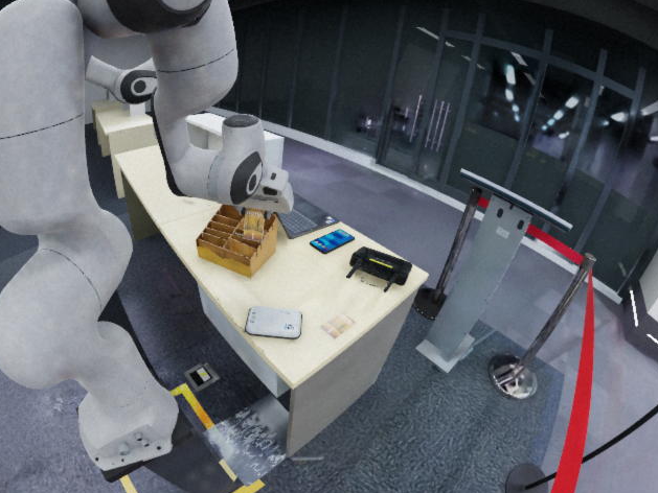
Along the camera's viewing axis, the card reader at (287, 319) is 69.5 centimeters out.
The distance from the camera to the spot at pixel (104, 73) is 51.3 centimeters.
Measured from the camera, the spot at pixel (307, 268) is 90.3 centimeters away.
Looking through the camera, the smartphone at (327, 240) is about 103.5 centimeters away.
